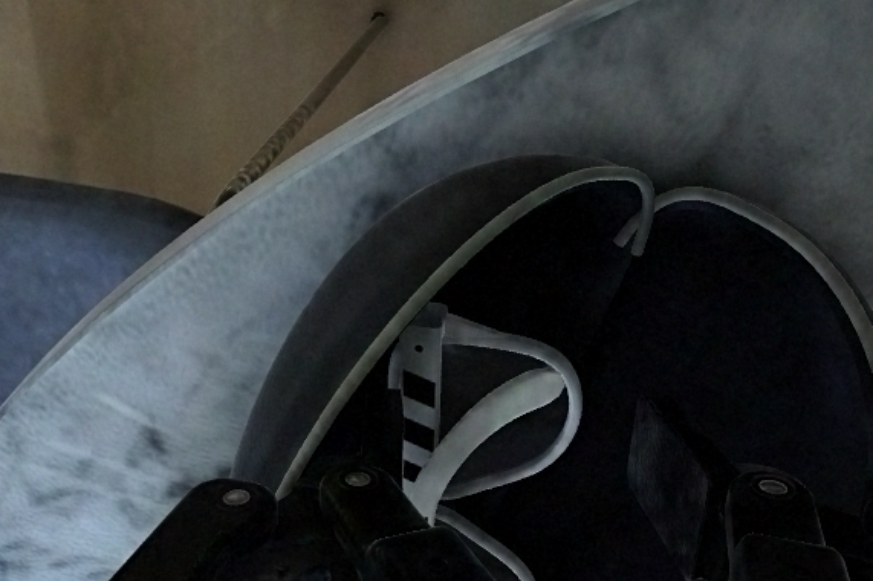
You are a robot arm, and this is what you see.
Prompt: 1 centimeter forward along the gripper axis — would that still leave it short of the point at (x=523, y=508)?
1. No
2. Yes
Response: 2

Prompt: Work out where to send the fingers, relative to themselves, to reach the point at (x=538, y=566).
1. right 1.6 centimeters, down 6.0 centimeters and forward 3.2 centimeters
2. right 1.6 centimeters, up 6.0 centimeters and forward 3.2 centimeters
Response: 1

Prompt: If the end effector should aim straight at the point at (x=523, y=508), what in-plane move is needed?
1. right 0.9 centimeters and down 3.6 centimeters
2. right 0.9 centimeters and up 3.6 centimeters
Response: 1

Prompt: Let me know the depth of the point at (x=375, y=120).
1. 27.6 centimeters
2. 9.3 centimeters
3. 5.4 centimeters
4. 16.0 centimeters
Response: 4

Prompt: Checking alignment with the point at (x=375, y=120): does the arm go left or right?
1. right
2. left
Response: 2

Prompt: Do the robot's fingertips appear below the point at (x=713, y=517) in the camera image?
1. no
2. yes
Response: 1

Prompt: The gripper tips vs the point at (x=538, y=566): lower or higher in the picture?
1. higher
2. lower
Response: 1

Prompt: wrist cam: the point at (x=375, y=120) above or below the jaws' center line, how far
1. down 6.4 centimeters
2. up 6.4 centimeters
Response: 2

